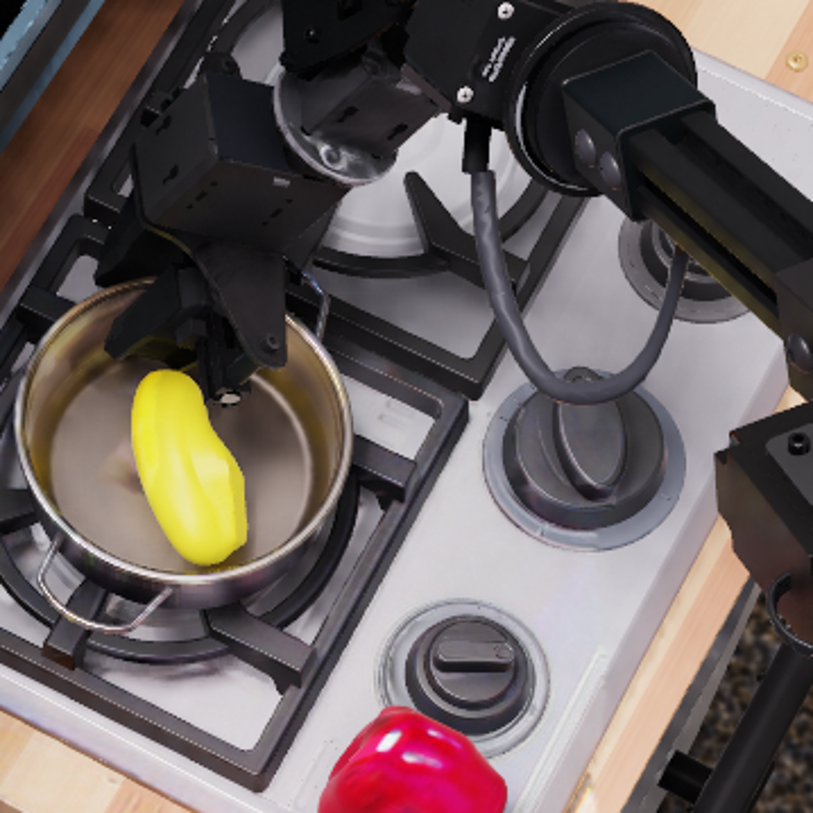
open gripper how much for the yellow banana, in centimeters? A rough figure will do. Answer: 3 cm
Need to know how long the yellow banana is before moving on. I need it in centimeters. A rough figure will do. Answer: 6 cm
